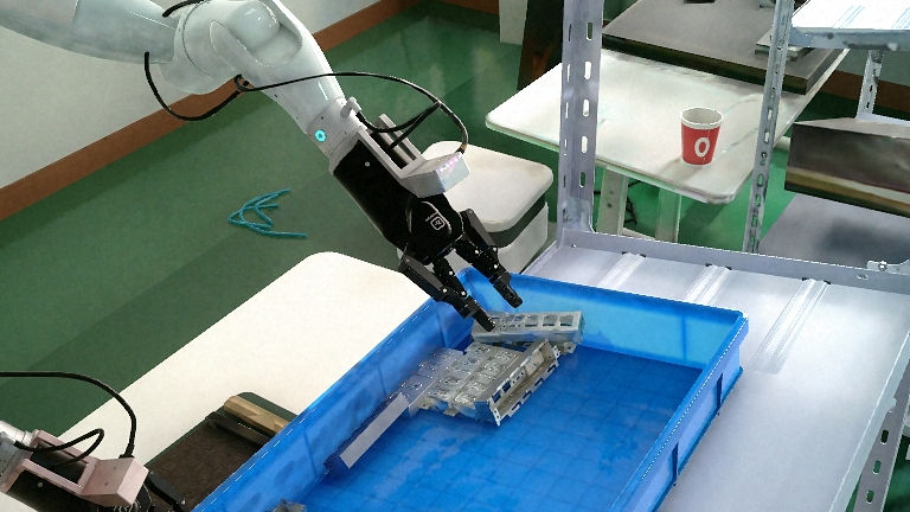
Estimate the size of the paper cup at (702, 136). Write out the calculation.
Physical size ≈ 13.0 cm
Edge pixels: (702, 108), (702, 164)
Apparent size = 164 − 108 = 56 px
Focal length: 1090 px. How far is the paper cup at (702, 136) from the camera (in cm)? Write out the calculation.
Distance = focal length × physical size ÷ apparent size = 1090 × 13.0 ÷ 56 = 253.0 cm
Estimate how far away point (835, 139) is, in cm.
232.9
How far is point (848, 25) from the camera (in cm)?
222.9
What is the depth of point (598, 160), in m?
2.48
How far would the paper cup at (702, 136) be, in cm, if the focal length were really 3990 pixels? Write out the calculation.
Distance = focal length × physical size ÷ apparent size = 3990 × 13.0 ÷ 56 = 926.2 cm
